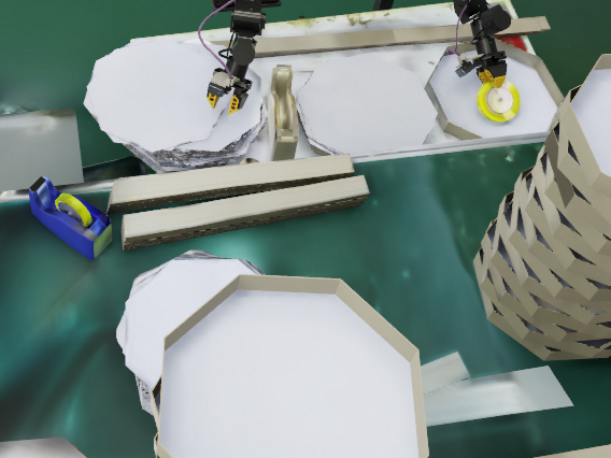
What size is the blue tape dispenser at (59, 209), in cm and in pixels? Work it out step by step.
True size ~ 22.9 cm
Opposite edges: (29, 188), (108, 244)
Size in the image = sqrt((108 - 29)**2 + (244 - 188)**2) = 97 px
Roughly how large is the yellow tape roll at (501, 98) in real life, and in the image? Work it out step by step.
True size ~ 12.9 cm
Opposite edges: (476, 101), (520, 101)
Size in the image = 520 - 476 = 44 px
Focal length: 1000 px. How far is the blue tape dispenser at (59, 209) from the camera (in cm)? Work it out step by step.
Distance from the camera = focal length * true size / size in the image = 1000 * 22.9 / 97 = 236.1 cm
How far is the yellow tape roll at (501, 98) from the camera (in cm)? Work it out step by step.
Distance from the camera = focal length * true size / size in the image = 1000 * 12.9 / 44 = 293.2 cm
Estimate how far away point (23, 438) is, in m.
2.110
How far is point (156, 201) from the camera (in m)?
2.412
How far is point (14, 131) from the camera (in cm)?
305.3
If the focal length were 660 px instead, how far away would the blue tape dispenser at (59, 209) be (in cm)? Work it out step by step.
Distance from the camera = focal length * true size / size in the image = 660 * 22.9 / 97 = 155.8 cm
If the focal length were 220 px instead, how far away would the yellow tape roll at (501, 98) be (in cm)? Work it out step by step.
Distance from the camera = focal length * true size / size in the image = 220 * 12.9 / 44 = 64.5 cm
